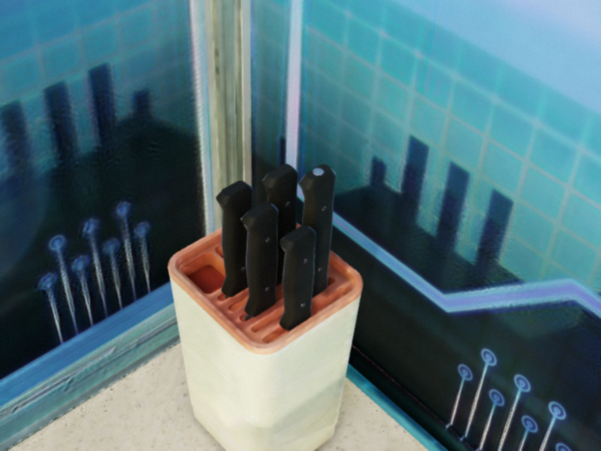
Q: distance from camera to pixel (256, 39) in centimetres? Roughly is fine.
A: 88
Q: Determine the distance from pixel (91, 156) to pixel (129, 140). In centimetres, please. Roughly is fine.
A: 4
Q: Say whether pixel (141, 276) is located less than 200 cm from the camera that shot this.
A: yes
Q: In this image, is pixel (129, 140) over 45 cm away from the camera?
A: yes
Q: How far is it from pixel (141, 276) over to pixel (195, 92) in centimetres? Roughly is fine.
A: 22
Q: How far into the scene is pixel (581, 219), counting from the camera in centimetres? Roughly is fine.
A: 67
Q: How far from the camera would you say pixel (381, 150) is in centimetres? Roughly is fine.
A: 81
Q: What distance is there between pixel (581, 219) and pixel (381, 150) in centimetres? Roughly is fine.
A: 20
